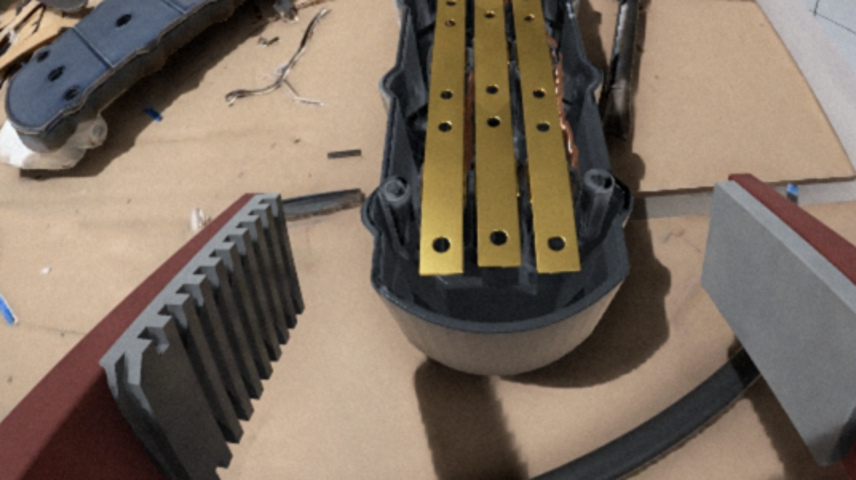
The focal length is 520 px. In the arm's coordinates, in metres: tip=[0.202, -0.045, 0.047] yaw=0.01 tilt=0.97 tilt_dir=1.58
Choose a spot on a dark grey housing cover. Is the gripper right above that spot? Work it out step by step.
Dark grey housing cover: pixel (171, 2)
Going straight down, the gripper lands at: (501, 266)
Offset right in the picture: about -0.119 m
Offset up in the picture: about 0.117 m
Picture right, in the arm's axes = (cos(yaw), sin(yaw)) = (cos(0.01), sin(0.01)) = (1.000, 0.010)
Picture up, in the arm's axes = (-sin(yaw), cos(yaw)) = (-0.010, 1.000)
Move = offset right * picture right + offset up * picture up = -0.119 * (1.000, 0.010) + 0.117 * (-0.010, 1.000) = (-0.120, 0.116) m
New position = tip + move = (0.202, -0.045) + (-0.120, 0.116) = (0.082, 0.071) m
Length of the move = sqrt((-0.120)^2 + 0.116^2) = 0.167 m
Lined up (within 0.02 m)? 0.167 >= 0.02, so no
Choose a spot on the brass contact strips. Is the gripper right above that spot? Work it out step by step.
Brass contact strips: pixel (436, 171)
Going straight down, the gripper lands at: (501, 266)
Offset right in the picture: about -0.011 m
Offset up in the picture: about 0.018 m
Picture right, in the arm's axes = (cos(yaw), sin(yaw)) = (cos(0.01), sin(0.01)) = (1.000, 0.010)
Picture up, in the arm's axes = (-sin(yaw), cos(yaw)) = (-0.010, 1.000)
Move = offset right * picture right + offset up * picture up = -0.011 * (1.000, 0.010) + 0.018 * (-0.010, 1.000) = (-0.011, 0.018) m
New position = tip + move = (0.202, -0.045) + (-0.011, 0.018) = (0.191, -0.027) m
Length of the move = sqrt((-0.011)^2 + 0.018^2) = 0.021 m
Lined up (within 0.02 m)? 0.021 >= 0.02, so no
